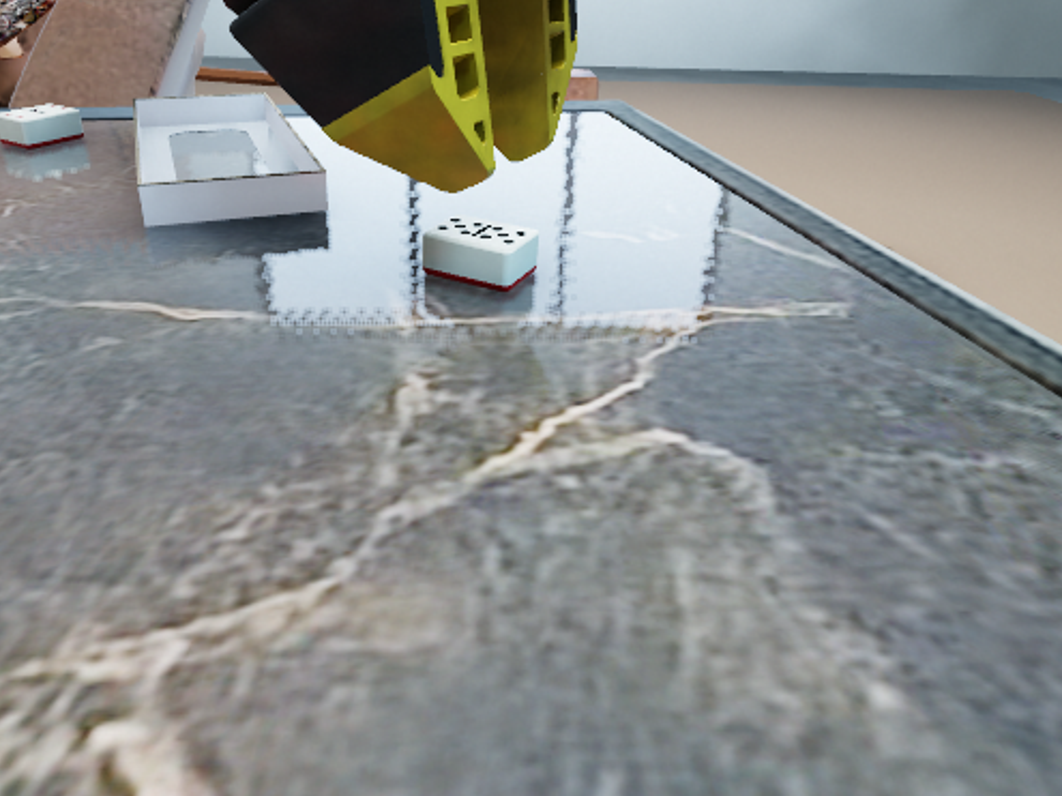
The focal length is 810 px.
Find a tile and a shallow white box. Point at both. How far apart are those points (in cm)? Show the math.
Tile: pixel (458, 254), depth ≈ 23.4 cm
Shallow white box: pixel (224, 151), depth ≈ 36.2 cm
Gap across the image ≈ 12.1 cm
Depth gap = 36.2 - 23.4 = 12.8 cm
Distance = sqrt(gap across the image^2 + depth gap^2) = sqrt(12.1^2 + 12.8^2) = 17.6 cm
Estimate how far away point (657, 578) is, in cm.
13.3
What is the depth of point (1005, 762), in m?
0.105
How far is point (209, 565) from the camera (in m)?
0.133
